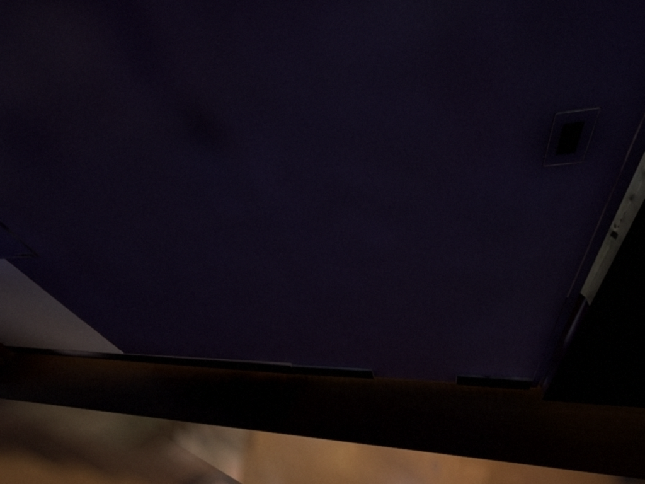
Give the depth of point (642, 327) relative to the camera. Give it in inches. 38.1 inches
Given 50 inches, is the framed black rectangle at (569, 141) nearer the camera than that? yes
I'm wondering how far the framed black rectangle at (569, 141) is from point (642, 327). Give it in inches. 27.3 inches
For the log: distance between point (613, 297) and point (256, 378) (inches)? 61.8 inches
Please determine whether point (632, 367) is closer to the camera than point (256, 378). yes
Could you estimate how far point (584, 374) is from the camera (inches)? 46.8 inches
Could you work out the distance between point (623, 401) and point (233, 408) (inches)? 67.2 inches
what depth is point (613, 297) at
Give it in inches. 35.6 inches
